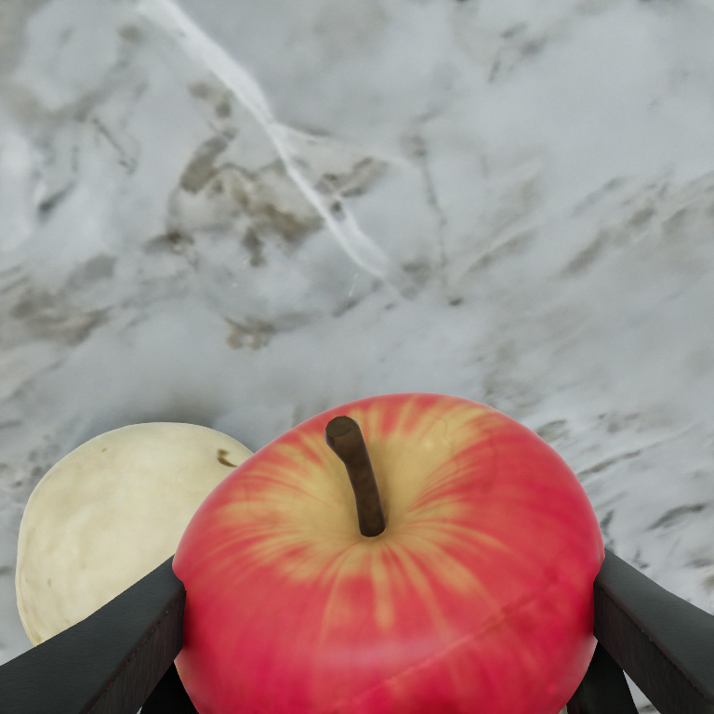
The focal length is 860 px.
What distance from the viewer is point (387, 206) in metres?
0.232

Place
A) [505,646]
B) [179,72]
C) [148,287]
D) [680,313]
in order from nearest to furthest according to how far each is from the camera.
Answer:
[505,646], [179,72], [148,287], [680,313]

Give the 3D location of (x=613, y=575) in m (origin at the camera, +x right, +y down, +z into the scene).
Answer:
(0.036, 0.031, 0.120)

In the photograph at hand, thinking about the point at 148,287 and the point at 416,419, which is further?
the point at 148,287

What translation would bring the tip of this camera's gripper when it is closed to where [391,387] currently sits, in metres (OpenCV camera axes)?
(0.006, -0.027, 0.110)

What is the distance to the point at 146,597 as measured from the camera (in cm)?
11.7

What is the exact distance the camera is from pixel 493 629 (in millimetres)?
108

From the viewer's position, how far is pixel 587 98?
0.742 ft

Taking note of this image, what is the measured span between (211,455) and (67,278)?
6.0cm

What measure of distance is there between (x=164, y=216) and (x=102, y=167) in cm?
1.9

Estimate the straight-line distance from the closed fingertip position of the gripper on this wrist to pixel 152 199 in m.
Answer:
0.120

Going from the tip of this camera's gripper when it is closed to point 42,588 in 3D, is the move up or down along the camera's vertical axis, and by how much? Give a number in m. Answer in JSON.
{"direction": "down", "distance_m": 0.021}

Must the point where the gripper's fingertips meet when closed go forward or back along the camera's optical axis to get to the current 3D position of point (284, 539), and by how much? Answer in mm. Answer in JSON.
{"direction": "back", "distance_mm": 26}

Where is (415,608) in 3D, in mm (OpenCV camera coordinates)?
(7, 32, 108)

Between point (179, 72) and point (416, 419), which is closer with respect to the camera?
point (416, 419)

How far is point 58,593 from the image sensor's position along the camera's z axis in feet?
0.690

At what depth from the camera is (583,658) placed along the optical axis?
11.9 cm

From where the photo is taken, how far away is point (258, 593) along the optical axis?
11.4 cm

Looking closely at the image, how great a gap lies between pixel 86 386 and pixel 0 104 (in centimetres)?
7.9

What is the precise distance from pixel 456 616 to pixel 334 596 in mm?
16

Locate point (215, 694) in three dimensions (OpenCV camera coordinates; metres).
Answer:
(-0.019, 0.045, 0.115)

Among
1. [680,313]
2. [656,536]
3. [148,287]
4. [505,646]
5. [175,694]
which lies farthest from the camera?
[656,536]

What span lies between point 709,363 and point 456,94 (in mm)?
122

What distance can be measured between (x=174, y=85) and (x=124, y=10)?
0.78 inches

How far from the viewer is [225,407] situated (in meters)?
0.253

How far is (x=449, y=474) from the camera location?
126 millimetres
